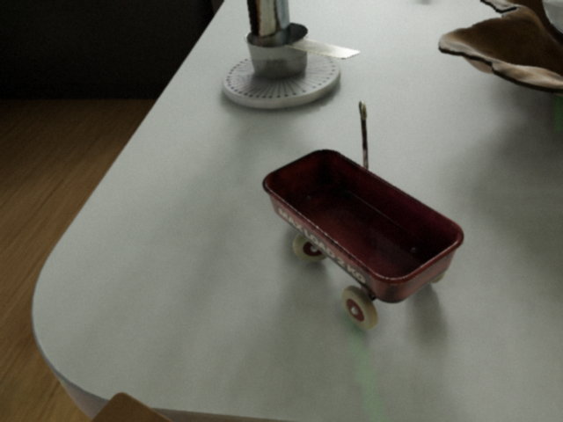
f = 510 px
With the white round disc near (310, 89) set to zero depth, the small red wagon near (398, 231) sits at -16.4 centimeters.
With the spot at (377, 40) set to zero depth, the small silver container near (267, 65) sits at -7.4 centimeters.
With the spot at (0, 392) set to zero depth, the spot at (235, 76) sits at -65.5 centimeters.
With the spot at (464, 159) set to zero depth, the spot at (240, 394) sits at -11.2 centimeters.
